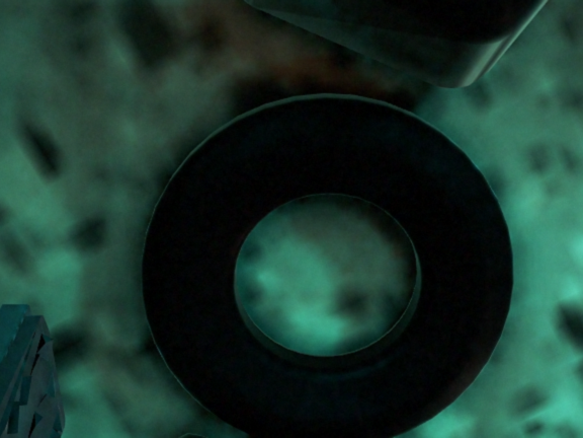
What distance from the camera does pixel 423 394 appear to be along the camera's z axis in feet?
0.421

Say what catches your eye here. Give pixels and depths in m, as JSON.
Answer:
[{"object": "dark ring", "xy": [448, 341], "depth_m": 0.126}]

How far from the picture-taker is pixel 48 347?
0.330 ft

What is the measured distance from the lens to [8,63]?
0.409ft

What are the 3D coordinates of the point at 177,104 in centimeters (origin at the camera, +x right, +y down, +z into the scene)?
(-1.8, -1.8, 12.6)

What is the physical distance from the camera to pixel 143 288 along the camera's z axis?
12.6 cm

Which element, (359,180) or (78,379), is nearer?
(359,180)

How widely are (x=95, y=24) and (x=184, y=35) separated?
0.045 feet

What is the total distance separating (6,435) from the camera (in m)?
0.088

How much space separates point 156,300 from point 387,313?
0.040 metres

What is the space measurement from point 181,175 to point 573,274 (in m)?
0.068

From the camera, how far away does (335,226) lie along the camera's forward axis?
132 millimetres

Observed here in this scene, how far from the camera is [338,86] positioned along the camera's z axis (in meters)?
0.126

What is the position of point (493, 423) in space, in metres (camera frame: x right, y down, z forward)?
(0.036, 0.037, 0.143)

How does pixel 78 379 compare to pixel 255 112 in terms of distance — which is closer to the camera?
pixel 255 112

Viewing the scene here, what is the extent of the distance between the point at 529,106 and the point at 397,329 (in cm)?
4.2

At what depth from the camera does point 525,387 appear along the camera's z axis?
14.1cm
